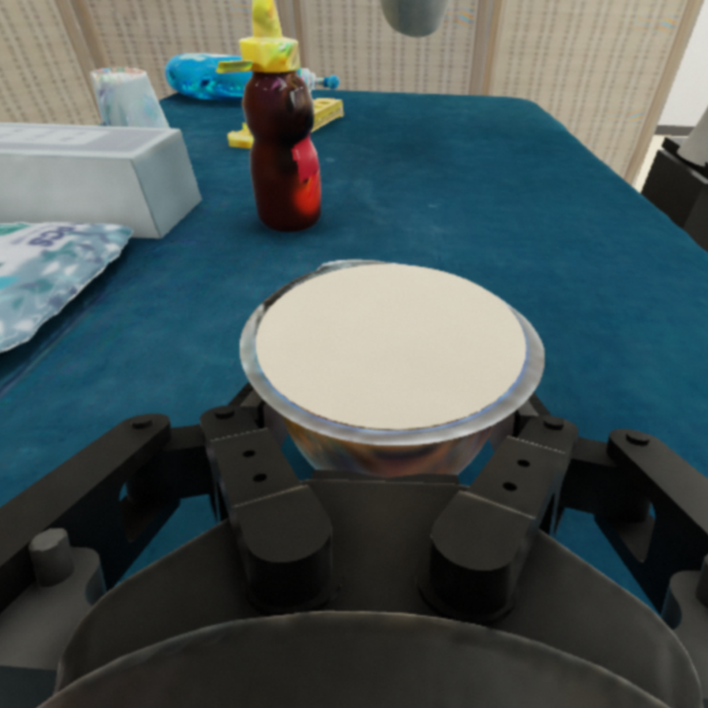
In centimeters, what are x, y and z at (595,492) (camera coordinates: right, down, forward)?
(6.0, 3.3, 10.1)

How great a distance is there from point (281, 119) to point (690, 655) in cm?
32.5

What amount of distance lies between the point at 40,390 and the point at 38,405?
11 millimetres

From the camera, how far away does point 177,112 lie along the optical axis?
69.3 cm

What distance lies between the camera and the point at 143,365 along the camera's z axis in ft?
0.767

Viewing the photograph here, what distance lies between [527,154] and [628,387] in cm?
42.6

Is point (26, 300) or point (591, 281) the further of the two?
point (591, 281)

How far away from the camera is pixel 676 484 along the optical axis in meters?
0.082

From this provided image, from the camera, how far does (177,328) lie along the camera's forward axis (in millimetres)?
257

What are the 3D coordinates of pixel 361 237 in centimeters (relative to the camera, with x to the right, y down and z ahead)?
(0.8, -9.7, 34.6)

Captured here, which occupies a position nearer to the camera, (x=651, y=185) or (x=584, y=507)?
(x=584, y=507)

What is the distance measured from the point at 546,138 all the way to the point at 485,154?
0.141m

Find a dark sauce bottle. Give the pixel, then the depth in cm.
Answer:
[275,136], 30.1 cm

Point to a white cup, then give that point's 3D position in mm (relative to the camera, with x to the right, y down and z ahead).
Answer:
[124,83], at (-217, -260, 416)

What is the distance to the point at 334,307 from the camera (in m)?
0.140

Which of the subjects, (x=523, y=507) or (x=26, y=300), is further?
(x=26, y=300)

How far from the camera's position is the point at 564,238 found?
0.340m

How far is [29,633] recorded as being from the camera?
0.067 meters

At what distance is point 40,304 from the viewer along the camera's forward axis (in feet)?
0.813
